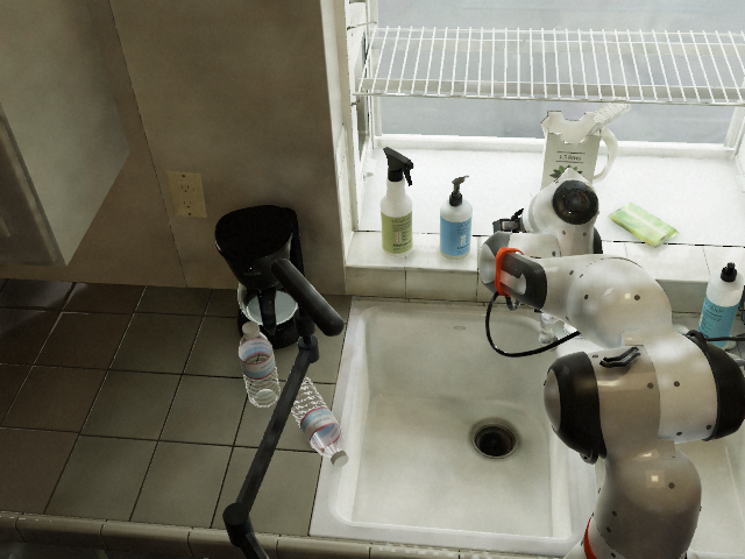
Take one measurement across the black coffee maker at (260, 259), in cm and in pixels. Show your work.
Actual span ~ 16.6 cm
Endpoints: (252, 207), (265, 288)
Span in the image = sqrt((265 - 252)**2 + (288 - 207)**2) = 82 px
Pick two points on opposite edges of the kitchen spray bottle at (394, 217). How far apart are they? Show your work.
Actual span ~ 6.2 cm
Endpoints: (380, 217), (411, 217)
Span in the image = 411 - 380 = 31 px
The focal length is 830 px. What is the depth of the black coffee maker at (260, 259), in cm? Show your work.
Depth = focal length * actual span / span in the image = 830 * 16.6 / 82 = 168.0 cm
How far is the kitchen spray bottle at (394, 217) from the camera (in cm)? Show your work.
Depth = focal length * actual span / span in the image = 830 * 6.2 / 31 = 166.0 cm
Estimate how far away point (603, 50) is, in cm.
171.2
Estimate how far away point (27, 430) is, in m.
1.56
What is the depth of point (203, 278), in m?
1.80
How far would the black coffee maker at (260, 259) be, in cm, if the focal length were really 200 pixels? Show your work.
Depth = focal length * actual span / span in the image = 200 * 16.6 / 82 = 40.5 cm
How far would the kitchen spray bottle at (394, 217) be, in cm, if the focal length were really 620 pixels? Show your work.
Depth = focal length * actual span / span in the image = 620 * 6.2 / 31 = 124.0 cm
